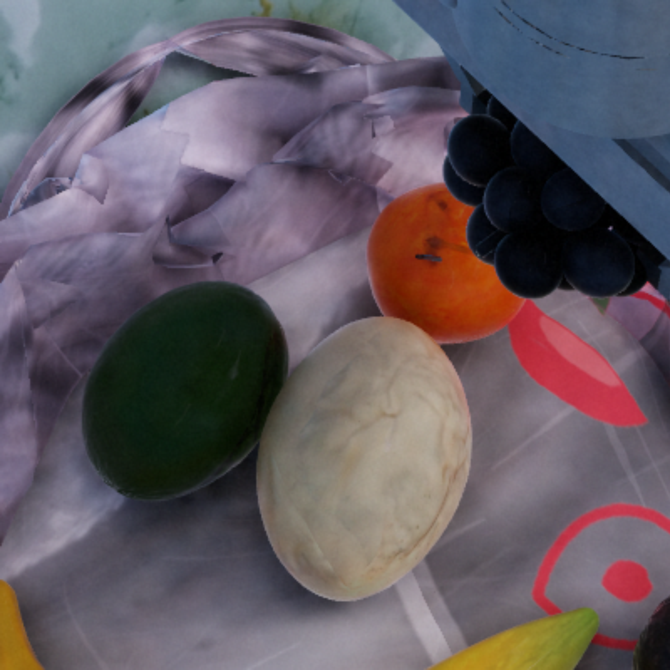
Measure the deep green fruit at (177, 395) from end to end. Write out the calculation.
True size: about 7.4 cm
Edge pixels: (98, 475), (269, 305)
Size in pixels = sqrt((269 - 98)^2 + (475 - 305)^2) = 241 px
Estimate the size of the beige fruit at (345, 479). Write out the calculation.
True size: about 8.2 cm
Edge pixels: (281, 561), (445, 355)
Size in pixels = sqrt((445 - 281)^2 + (561 - 355)^2) = 263 px
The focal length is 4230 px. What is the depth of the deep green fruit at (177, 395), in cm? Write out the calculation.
Distance = focal length * true size / size in pixels = 4230 * 7.4 / 241 = 129.9 cm
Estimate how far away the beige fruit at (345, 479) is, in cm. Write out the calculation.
Distance = focal length * true size / size in pixels = 4230 * 8.2 / 263 = 131.9 cm
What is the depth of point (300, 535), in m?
1.280
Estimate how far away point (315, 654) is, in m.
1.310
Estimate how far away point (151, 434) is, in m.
1.285
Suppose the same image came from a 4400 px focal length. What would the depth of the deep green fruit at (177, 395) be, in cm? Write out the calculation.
Distance = focal length * true size / size in pixels = 4400 * 7.4 / 241 = 135.1 cm
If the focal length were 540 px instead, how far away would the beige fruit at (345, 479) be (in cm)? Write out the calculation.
Distance = focal length * true size / size in pixels = 540 * 8.2 / 263 = 16.8 cm
